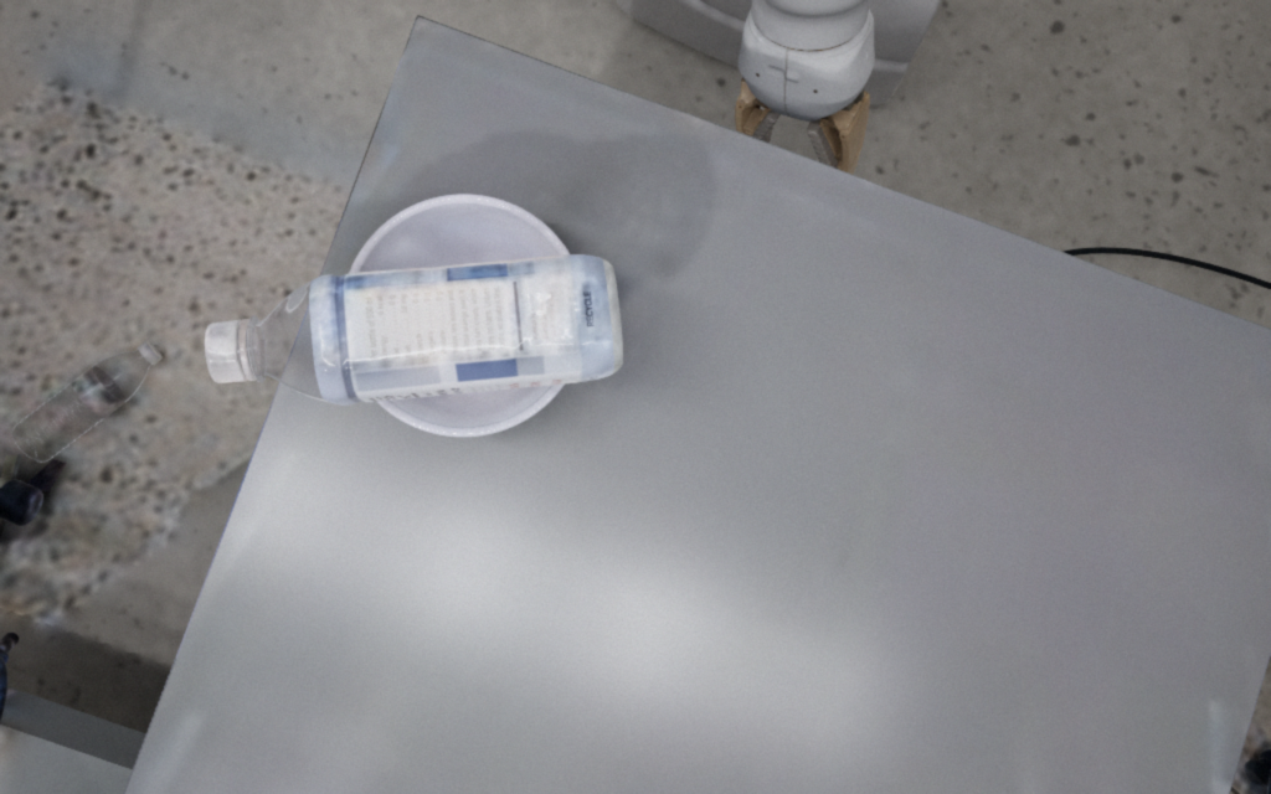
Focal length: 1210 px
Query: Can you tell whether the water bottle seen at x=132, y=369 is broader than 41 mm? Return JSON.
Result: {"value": true}
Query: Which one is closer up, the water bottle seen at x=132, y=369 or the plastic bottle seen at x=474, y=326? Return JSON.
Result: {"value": "plastic bottle"}
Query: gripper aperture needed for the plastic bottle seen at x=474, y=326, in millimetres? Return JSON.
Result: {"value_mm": 62}
